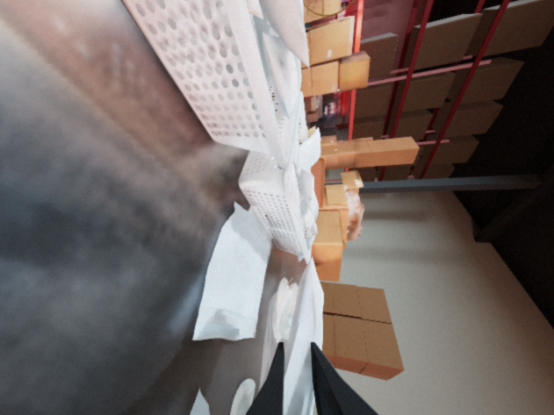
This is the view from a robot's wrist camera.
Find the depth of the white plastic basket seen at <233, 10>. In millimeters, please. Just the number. 110
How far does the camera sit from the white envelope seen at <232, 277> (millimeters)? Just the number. 281
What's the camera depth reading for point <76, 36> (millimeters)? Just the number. 117
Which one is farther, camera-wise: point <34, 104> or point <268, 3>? point <268, 3>
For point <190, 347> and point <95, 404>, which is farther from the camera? point <190, 347>
